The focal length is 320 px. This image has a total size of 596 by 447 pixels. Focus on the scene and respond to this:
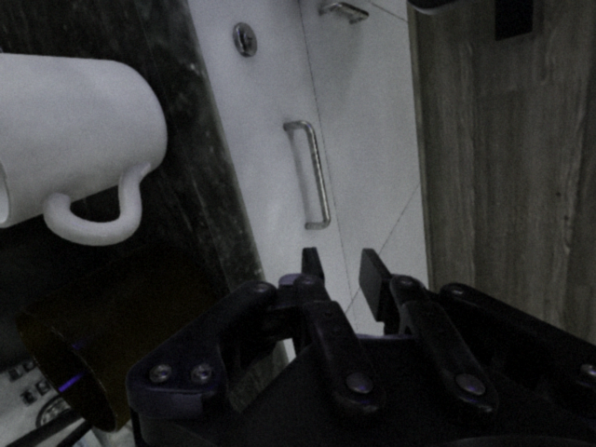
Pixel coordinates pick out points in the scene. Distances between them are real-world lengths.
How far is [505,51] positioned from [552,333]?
3.034ft

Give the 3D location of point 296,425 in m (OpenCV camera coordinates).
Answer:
(0.000, 0.043, 0.067)

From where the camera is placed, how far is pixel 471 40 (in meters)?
0.798

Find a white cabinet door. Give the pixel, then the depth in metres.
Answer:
(382, 126), 0.570 metres

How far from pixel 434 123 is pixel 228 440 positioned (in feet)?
3.274

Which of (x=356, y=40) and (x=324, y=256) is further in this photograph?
(x=356, y=40)

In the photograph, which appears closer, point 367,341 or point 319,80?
point 367,341

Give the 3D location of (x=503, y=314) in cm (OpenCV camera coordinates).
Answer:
(6.9, 3.0, 10.6)

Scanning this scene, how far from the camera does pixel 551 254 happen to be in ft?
2.970

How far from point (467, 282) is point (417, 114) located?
0.576 meters

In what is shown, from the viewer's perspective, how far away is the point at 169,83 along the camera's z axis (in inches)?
7.10

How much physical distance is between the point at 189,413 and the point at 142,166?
0.467 ft

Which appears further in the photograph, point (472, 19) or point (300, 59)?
point (472, 19)

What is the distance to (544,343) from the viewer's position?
0.094m

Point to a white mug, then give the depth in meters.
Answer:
(54,114), 0.131 meters

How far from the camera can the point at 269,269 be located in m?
0.275

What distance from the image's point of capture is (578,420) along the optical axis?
0.071 metres

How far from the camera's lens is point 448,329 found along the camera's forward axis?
9.0cm

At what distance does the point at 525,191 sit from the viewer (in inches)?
34.39
